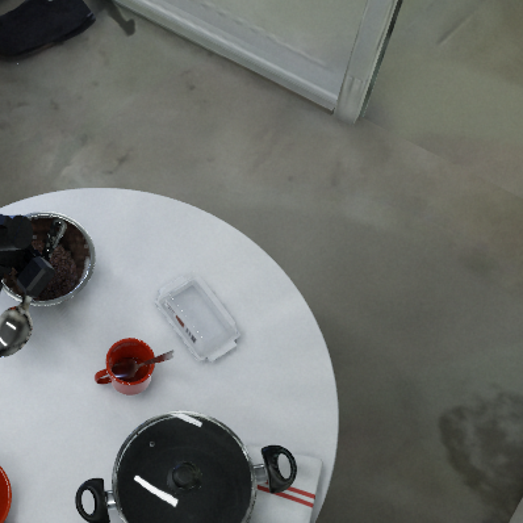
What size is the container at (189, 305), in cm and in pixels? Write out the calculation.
True span ≈ 15.6 cm
Opposite edges: (172, 281), (221, 346)
Span in the image = √((221 - 172)² + (346 - 281)²) = 81 px
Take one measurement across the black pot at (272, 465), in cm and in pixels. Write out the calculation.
True span ≈ 8.2 cm
Opposite edges: (275, 445), (275, 493)
Span in the image = 493 - 445 = 48 px
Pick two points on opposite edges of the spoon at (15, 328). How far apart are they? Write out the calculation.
True span ≈ 6.8 cm
Opposite edges: (1, 314), (27, 340)
Span in the image = √((27 - 1)² + (340 - 314)²) = 37 px
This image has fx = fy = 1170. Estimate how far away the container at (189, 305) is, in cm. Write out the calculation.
Depth = focal length × true span / span in the image = 1170 × 15.6 / 81 = 225.3 cm
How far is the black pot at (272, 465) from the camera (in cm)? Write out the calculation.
Depth = focal length × true span / span in the image = 1170 × 8.2 / 48 = 199.9 cm
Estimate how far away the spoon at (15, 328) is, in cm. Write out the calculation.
Depth = focal length × true span / span in the image = 1170 × 6.8 / 37 = 215.0 cm
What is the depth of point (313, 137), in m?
3.330
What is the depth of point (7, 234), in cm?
187.3
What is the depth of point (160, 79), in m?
3.407
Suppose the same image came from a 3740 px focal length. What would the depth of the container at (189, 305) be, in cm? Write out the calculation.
Depth = focal length × true span / span in the image = 3740 × 15.6 / 81 = 720.3 cm
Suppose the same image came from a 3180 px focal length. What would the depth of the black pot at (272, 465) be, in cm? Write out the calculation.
Depth = focal length × true span / span in the image = 3180 × 8.2 / 48 = 543.2 cm
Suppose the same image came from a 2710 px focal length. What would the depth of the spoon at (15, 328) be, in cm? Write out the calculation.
Depth = focal length × true span / span in the image = 2710 × 6.8 / 37 = 498.1 cm
